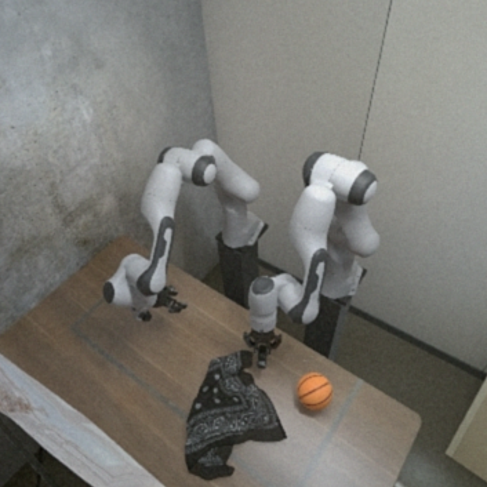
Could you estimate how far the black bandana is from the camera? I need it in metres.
1.38 m.
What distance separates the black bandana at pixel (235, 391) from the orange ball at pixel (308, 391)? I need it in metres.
0.26 m.
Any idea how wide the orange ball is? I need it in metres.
0.11 m.
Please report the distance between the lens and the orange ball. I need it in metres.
1.27 m.
